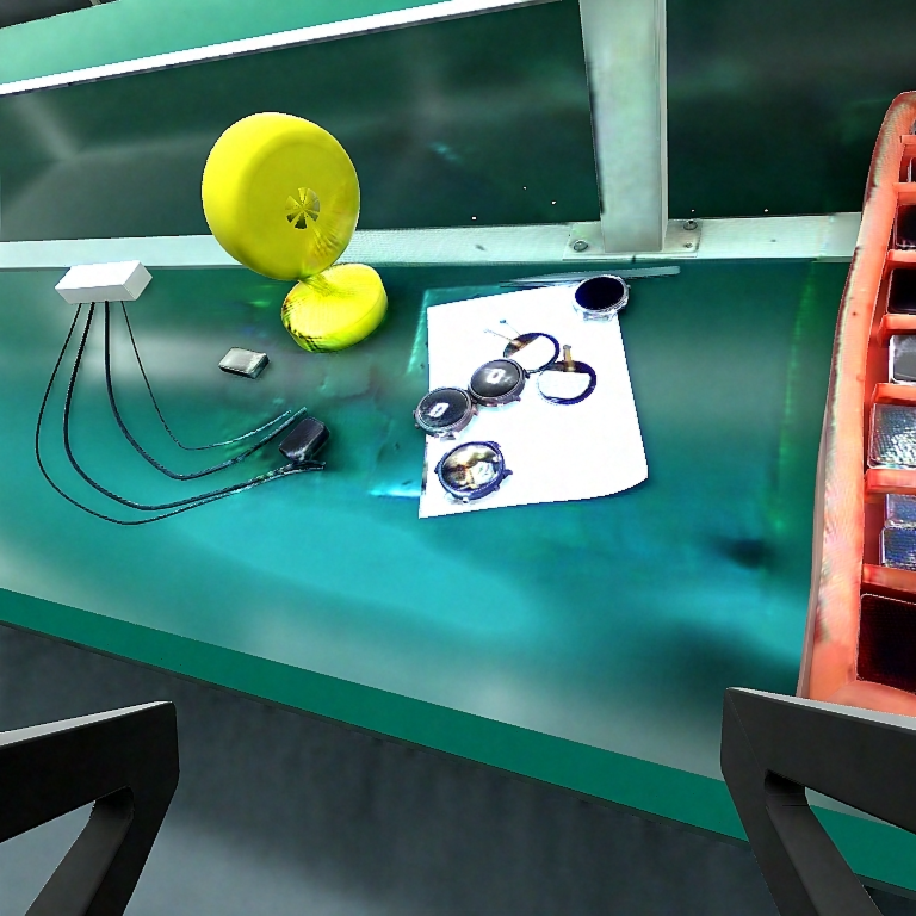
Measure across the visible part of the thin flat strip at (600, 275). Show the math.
Actual span ≈ 13.0 cm
Opposite edges: (516, 282), (679, 269)
Apparent span = √((679 - 516)² + (282 - 269)²) = 164 px
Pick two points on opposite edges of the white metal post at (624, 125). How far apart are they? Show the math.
Actual span ≈ 5.4 cm
Opposite edges: (591, 126), (666, 124)
Apparent span = √((666 - 591)² + (126 - 124)²) = 75 px
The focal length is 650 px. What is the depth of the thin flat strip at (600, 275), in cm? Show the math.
Depth = focal length · actual span / apparent span = 650 · 13.0 / 164 = 51.5 cm
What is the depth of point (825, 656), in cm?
29.2
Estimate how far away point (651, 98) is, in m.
0.428
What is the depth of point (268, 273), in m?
0.496
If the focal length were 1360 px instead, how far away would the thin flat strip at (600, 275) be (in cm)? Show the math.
Depth = focal length · actual span / apparent span = 1360 · 13.0 / 164 = 107.8 cm
